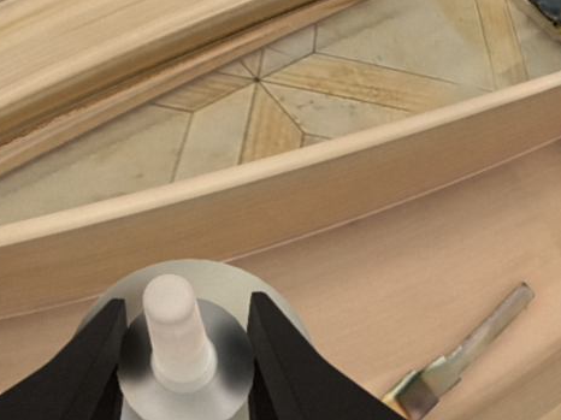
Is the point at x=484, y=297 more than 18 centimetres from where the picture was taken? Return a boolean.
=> true
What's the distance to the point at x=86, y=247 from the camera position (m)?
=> 0.200 metres from the camera.
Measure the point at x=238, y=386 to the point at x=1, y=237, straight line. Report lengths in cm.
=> About 12.9 centimetres, straight-line.
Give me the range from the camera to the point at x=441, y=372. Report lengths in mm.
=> Its depth is about 269 millimetres.
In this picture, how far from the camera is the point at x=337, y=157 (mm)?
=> Looks like 214 millimetres.
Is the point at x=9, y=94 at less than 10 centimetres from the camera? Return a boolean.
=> false
